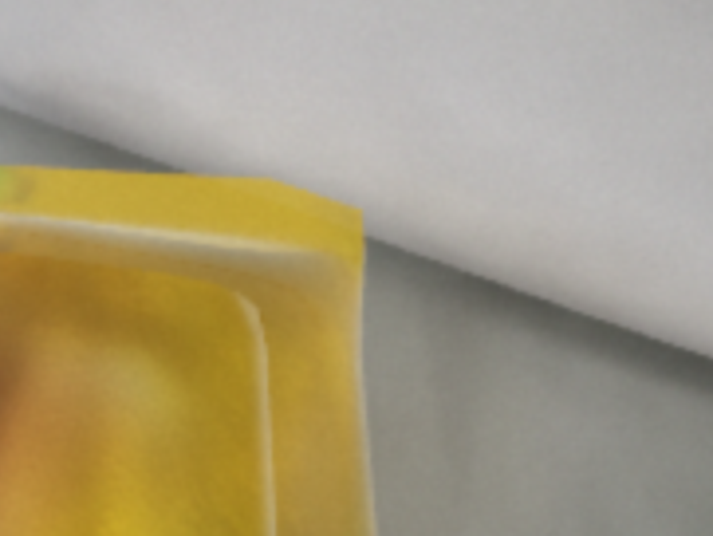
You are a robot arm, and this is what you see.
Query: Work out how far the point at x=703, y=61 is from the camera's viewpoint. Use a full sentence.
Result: The point at x=703, y=61 has a depth from the camera of 10.7 cm.
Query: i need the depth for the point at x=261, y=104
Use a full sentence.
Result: The point at x=261, y=104 has a depth from the camera of 15.0 cm.
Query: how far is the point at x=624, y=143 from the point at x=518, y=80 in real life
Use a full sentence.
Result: Measured point to point, the point at x=518, y=80 and the point at x=624, y=143 are 1.3 cm apart.
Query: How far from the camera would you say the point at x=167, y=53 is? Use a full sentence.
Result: The photo places the point at x=167, y=53 at a depth of 14.5 cm.
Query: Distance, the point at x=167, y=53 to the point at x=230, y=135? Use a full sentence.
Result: The segment joining the point at x=167, y=53 and the point at x=230, y=135 has a length of 2.2 cm.
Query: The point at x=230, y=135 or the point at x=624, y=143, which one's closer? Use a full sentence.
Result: Between the point at x=624, y=143 and the point at x=230, y=135, the one that comes first in depth is the point at x=624, y=143.
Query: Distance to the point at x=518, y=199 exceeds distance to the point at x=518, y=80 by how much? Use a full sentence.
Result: The range offset of the point at x=518, y=199 beyond the point at x=518, y=80 is 2.8 cm.
